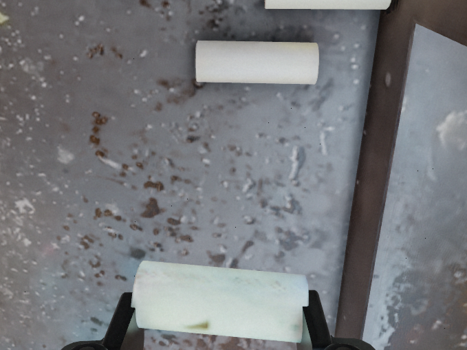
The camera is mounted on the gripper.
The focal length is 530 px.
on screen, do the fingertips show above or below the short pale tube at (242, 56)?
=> Below.
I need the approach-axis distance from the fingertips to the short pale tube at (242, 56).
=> Roughly 10 centimetres.
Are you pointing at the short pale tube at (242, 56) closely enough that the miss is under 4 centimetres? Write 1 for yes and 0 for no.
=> 0
